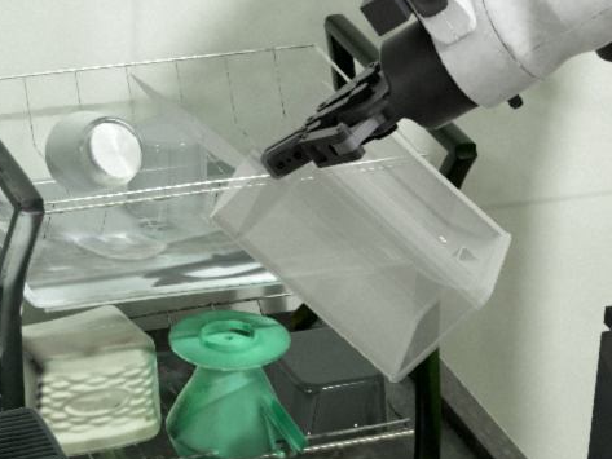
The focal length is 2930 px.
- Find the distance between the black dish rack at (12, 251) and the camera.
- That's 2.42 meters.
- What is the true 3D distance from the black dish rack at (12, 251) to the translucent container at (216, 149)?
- Roughly 0.22 meters.
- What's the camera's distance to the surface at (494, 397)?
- It's roughly 3.10 meters from the lens.
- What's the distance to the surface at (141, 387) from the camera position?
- I'd estimate 2.59 meters.
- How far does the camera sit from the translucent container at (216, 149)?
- Looks like 2.54 meters.
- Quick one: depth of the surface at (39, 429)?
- Maybe 2.08 meters.
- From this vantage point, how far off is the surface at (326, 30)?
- 2.77 meters from the camera.
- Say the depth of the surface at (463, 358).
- Around 3.06 meters.
